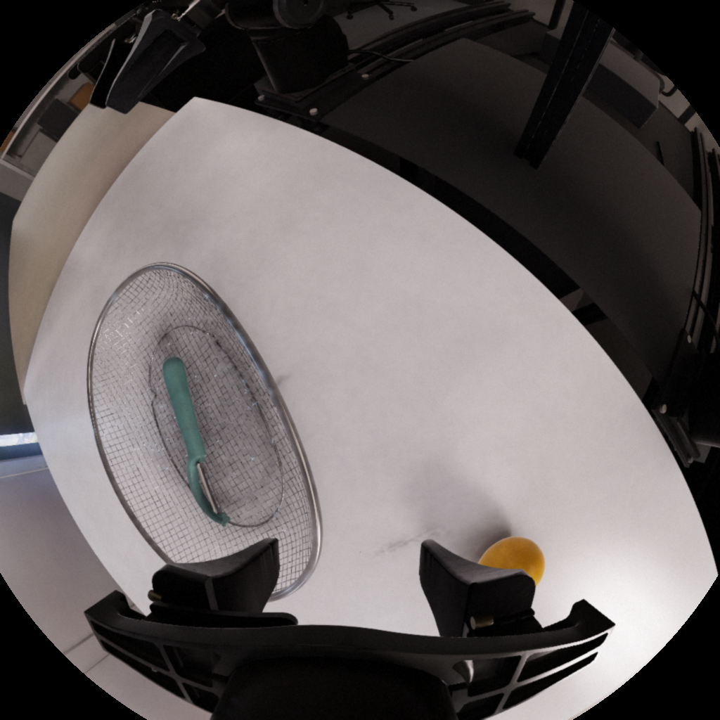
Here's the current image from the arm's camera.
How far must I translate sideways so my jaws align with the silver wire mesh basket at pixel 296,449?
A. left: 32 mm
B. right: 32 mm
A.
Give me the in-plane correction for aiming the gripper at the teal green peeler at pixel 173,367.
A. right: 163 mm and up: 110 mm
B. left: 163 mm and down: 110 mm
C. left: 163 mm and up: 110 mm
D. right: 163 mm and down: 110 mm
C.
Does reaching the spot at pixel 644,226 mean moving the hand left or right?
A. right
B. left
A.
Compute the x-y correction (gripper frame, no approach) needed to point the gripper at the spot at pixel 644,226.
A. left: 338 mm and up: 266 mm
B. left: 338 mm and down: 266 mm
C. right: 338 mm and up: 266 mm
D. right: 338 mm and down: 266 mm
C.
